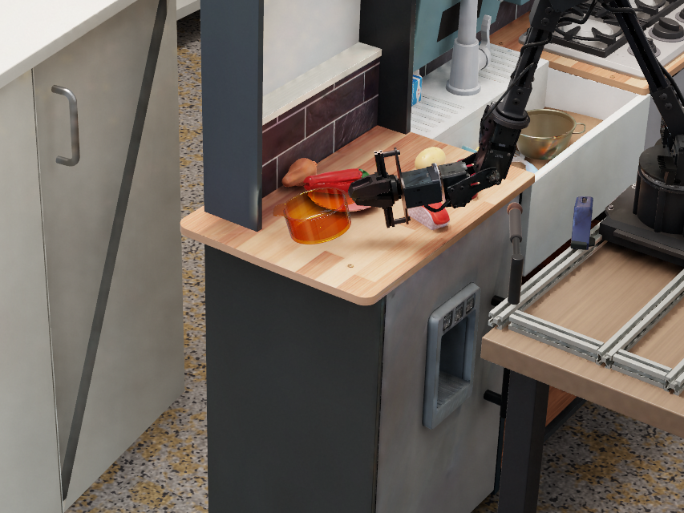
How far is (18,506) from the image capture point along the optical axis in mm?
2427

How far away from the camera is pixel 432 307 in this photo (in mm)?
2241

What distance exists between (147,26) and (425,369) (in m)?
0.615

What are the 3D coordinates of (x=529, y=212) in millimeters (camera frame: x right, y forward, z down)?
(247, 2362, -58)

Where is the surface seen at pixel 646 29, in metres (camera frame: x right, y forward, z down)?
(0.463, 2.725, -0.345)

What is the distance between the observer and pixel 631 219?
7.112 feet

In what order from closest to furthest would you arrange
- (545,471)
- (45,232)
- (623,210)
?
(623,210) < (45,232) < (545,471)

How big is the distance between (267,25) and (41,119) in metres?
0.313

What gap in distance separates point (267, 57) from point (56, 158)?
0.303 m

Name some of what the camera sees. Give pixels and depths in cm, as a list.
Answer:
- clear amber pot [326, 204]: 218.6 cm
- knob [660, 29]: 269.6 cm
- orange pear-shaped vegetable [305, 171]: 227.4 cm
- tap spout [469, 32]: 249.9 cm

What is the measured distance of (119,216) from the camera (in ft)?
8.247

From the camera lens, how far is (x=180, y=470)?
2.641 metres

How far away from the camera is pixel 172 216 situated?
8.619ft

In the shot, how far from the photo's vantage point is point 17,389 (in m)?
2.346

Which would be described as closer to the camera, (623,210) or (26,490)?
(623,210)

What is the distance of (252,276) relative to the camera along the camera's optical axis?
223.0cm

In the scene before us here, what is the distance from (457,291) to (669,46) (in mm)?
625

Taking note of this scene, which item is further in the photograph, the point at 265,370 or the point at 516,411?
the point at 265,370
